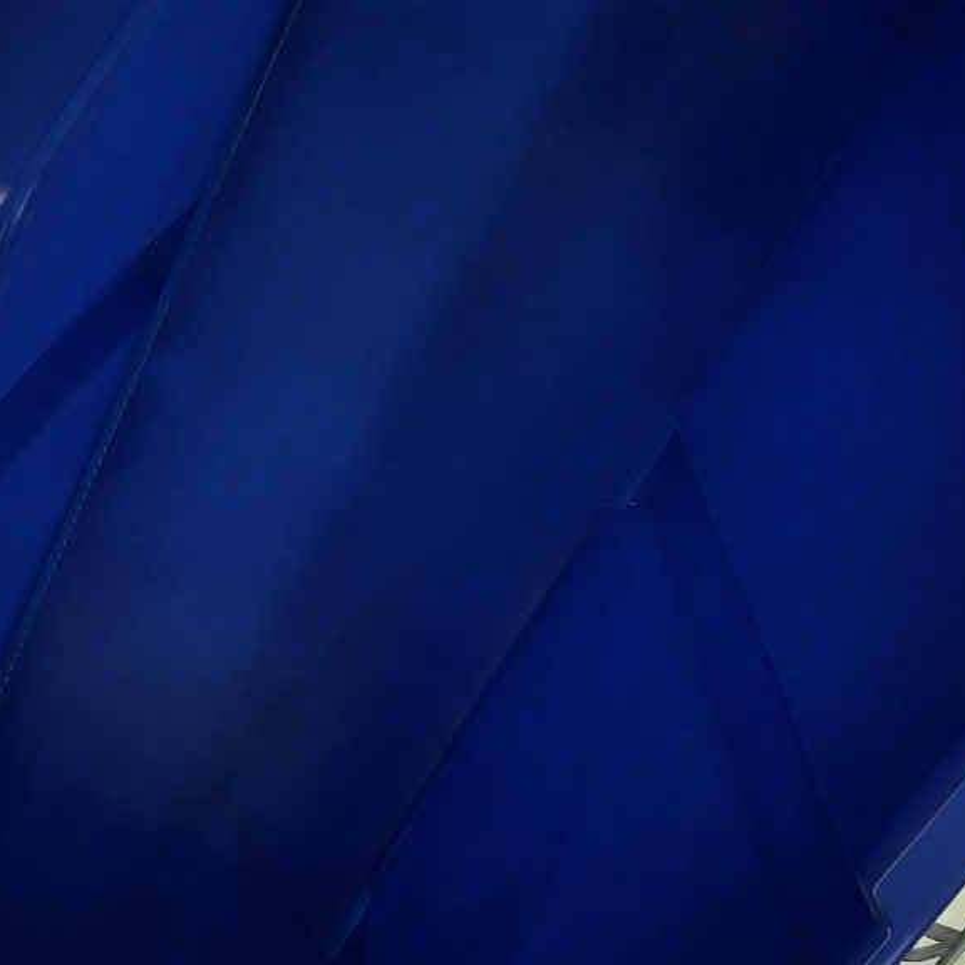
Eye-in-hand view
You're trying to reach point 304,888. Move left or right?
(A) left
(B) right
(A) left
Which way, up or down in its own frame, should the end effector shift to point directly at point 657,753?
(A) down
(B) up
(A) down
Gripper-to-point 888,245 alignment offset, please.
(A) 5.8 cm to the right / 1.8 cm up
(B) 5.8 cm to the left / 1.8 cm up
(A) 5.8 cm to the right / 1.8 cm up
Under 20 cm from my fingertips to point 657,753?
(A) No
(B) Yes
(B) Yes
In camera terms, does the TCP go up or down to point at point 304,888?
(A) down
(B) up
(A) down
